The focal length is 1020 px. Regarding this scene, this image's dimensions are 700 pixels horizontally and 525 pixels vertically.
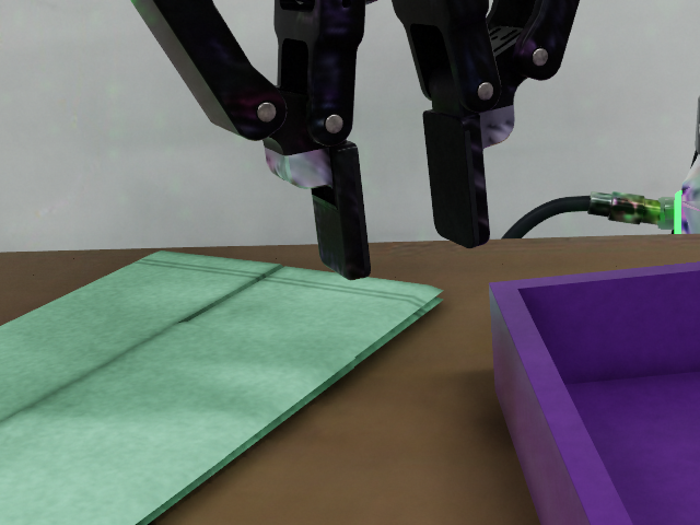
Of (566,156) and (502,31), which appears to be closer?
(502,31)

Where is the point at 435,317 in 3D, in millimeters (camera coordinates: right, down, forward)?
(34, 22, 410)

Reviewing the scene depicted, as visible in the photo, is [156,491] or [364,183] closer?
[156,491]

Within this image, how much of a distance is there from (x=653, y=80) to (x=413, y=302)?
2.479 feet

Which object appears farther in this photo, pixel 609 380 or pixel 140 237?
pixel 140 237

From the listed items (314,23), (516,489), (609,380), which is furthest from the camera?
(609,380)

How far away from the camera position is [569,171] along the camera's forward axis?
1.125 meters

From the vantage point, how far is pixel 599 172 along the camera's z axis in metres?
1.118

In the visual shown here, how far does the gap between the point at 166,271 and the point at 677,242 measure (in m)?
0.232

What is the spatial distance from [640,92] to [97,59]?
62.0 centimetres

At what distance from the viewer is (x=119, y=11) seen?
118.1cm

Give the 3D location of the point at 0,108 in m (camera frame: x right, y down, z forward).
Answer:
(-0.433, -0.191, 1.261)

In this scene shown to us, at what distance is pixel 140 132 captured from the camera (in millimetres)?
1228

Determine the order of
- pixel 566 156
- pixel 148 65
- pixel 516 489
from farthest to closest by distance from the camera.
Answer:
pixel 148 65
pixel 566 156
pixel 516 489

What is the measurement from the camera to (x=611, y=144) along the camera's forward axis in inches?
43.50

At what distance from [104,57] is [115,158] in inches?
4.82

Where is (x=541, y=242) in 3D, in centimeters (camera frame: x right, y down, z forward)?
(9.0, -1.0, 48.4)

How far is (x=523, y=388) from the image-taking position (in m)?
0.276

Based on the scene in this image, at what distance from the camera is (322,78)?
256mm

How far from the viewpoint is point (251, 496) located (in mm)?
298

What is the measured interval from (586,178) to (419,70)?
0.865m

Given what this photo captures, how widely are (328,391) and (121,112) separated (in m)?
0.934

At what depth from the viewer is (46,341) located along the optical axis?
402 mm
